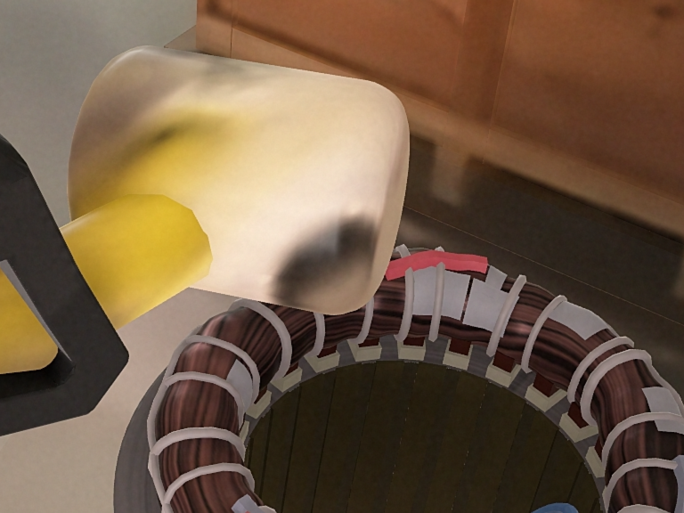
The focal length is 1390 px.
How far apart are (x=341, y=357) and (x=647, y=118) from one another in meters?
1.382

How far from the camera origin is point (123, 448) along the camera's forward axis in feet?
1.083

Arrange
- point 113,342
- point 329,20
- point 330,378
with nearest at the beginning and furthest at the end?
point 113,342 < point 330,378 < point 329,20

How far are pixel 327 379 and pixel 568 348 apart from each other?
62mm

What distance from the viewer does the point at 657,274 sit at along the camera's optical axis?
1.715 metres

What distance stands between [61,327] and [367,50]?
1619 mm

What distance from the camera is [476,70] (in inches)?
68.75

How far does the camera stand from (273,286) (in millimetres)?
270

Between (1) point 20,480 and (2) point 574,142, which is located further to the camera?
(2) point 574,142

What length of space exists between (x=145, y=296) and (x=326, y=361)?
0.103m

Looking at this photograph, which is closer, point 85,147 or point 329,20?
point 85,147

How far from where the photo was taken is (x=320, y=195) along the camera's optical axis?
0.258 metres

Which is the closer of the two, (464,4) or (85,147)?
(85,147)

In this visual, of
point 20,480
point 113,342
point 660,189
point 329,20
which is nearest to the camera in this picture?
point 113,342

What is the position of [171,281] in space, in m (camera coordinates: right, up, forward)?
(-0.032, -0.005, 0.263)

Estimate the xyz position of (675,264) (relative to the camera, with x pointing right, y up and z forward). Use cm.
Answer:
(40.5, -1.0, 169.8)

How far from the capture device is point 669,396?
332mm

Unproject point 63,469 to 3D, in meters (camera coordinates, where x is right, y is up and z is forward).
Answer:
(-0.096, -0.074, 0.477)

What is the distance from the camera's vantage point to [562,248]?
1.765 metres

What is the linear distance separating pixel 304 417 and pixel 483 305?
55mm

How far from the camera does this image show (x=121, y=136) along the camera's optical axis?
265 millimetres

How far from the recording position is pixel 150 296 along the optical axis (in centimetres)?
26.1

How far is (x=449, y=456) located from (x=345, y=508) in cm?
3.8
